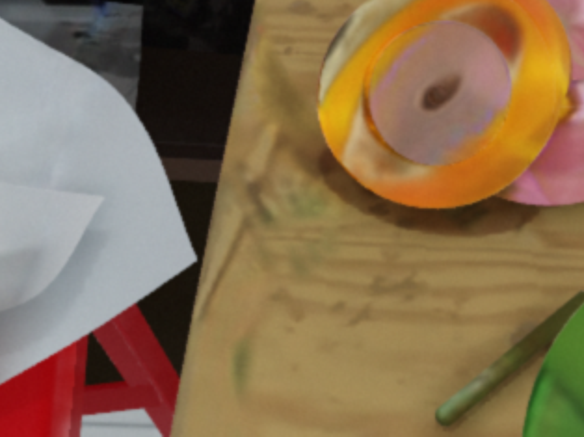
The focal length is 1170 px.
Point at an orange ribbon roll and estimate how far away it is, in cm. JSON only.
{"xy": [404, 90], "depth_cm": 31.8}
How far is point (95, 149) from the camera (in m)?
0.654
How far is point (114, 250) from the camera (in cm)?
63.2
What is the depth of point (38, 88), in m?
0.673
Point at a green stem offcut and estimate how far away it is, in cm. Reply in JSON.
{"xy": [484, 387], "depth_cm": 29.1}
